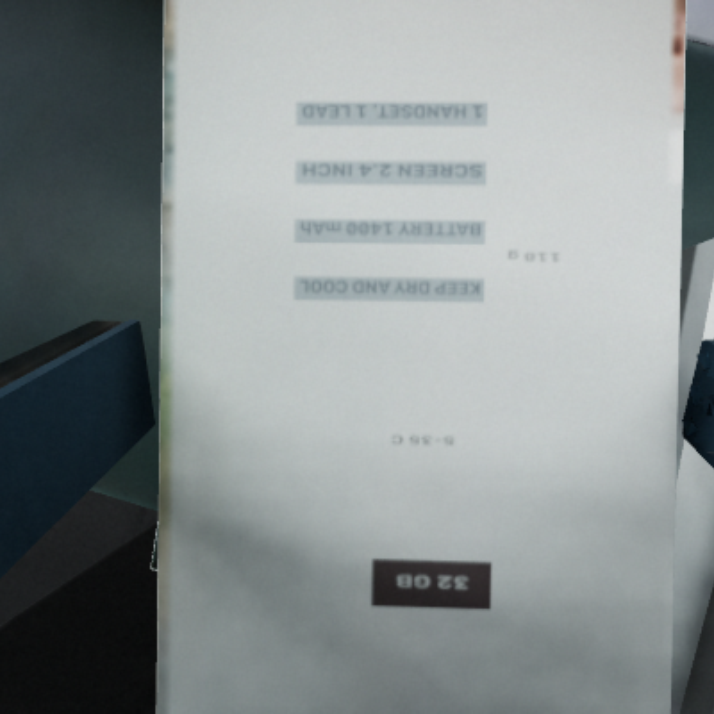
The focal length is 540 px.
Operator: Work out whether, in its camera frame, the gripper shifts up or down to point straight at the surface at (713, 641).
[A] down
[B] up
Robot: [A] down
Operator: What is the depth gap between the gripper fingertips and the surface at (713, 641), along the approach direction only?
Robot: 1.6 centimetres.
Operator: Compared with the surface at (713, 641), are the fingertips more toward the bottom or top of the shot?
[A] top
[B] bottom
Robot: [A] top
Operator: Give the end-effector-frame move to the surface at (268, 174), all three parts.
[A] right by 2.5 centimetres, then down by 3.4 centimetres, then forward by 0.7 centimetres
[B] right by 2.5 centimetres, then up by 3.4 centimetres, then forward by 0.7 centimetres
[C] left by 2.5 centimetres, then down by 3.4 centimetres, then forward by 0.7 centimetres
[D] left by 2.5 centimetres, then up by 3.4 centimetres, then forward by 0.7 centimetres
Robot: [D] left by 2.5 centimetres, then up by 3.4 centimetres, then forward by 0.7 centimetres
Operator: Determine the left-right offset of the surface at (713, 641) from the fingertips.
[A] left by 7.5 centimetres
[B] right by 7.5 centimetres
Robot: [B] right by 7.5 centimetres
